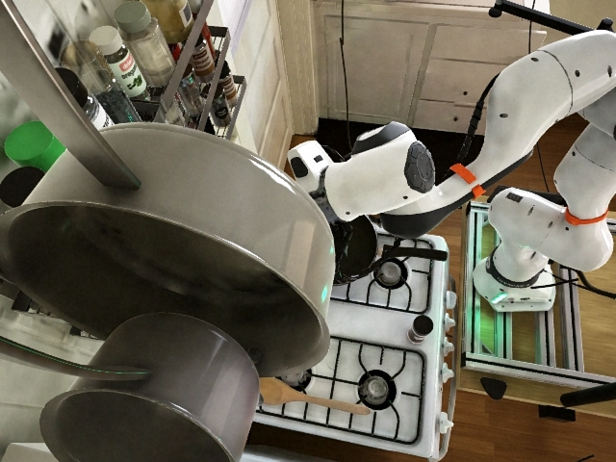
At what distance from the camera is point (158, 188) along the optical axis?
0.789 feet

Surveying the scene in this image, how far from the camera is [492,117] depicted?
0.664m

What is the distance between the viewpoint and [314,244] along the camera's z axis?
0.291 m

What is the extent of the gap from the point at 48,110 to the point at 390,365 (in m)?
1.135

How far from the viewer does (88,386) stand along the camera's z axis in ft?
0.989

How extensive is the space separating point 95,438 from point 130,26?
484mm

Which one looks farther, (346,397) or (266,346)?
(346,397)

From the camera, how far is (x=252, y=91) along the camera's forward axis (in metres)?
1.714

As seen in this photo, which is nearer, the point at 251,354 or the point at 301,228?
the point at 301,228

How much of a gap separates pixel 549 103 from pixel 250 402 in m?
0.566

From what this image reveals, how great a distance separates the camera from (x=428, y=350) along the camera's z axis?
3.839 feet

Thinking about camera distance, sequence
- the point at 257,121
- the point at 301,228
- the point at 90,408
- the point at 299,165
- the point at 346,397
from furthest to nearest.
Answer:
the point at 257,121 → the point at 346,397 → the point at 299,165 → the point at 90,408 → the point at 301,228

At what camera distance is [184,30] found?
2.221ft

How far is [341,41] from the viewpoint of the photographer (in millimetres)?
1996

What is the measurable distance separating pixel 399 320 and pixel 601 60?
2.609 feet

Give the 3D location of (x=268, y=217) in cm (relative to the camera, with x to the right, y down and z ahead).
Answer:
(-2.4, -0.8, 26.2)

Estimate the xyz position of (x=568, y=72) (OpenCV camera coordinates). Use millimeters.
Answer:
(362, -220, 601)
